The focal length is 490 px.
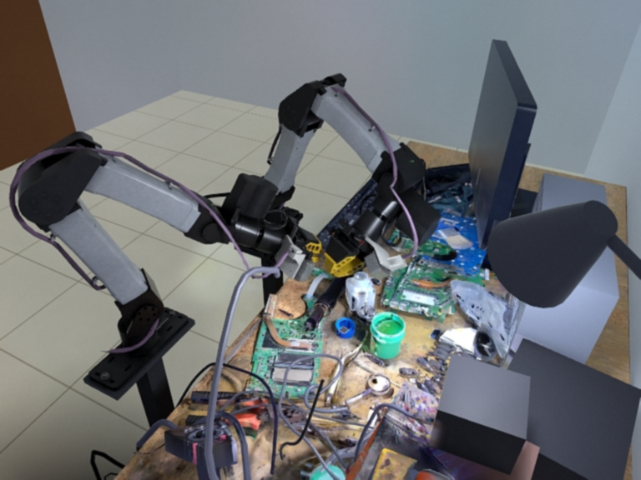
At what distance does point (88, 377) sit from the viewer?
869 millimetres

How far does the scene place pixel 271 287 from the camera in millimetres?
1354

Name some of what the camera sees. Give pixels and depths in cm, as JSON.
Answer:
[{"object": "plastic bag", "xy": [490, 310], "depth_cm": 93.6}, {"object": "lamp", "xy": [559, 247], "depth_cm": 44.3}]

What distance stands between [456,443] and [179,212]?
52.4cm

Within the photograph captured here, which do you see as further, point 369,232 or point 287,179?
point 287,179

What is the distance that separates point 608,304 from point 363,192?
763 millimetres

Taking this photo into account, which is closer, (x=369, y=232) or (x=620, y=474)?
(x=620, y=474)

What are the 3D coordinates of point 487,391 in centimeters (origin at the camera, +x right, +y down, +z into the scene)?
(20.6, 18.7, 60.0)

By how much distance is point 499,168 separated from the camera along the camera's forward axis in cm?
96.3

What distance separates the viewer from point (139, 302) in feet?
2.73

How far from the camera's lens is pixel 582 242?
43.1cm

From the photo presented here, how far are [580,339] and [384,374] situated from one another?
12.82 inches

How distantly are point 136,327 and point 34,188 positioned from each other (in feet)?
1.00

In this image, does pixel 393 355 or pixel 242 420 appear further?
pixel 393 355

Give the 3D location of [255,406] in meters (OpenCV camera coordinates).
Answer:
(-0.107, 0.275, 0.804)

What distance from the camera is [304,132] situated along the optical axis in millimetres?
992

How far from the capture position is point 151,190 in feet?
2.44

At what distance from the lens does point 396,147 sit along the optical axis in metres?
0.88
